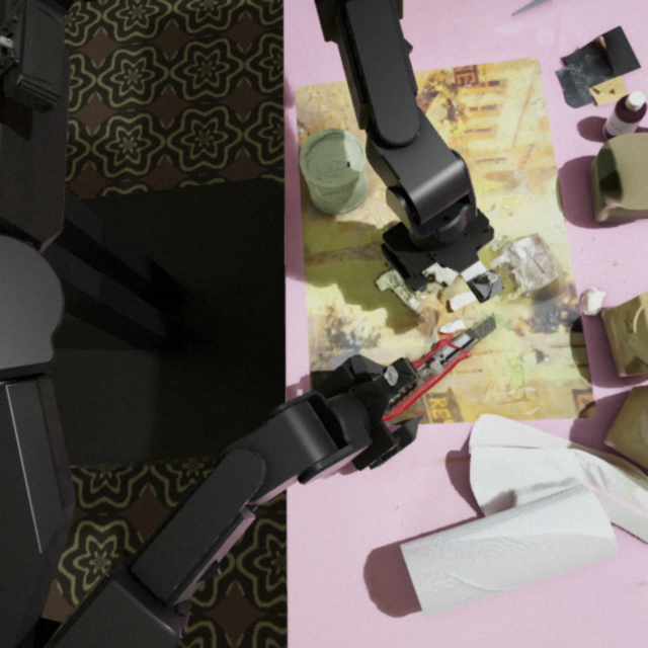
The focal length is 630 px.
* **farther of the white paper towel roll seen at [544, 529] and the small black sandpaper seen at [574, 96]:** the small black sandpaper
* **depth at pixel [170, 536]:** 0.56 m
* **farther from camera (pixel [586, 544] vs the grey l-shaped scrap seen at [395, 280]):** the grey l-shaped scrap seen at [395, 280]
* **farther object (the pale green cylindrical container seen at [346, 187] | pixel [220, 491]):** the pale green cylindrical container seen at [346, 187]
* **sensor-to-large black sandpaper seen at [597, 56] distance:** 0.83 m
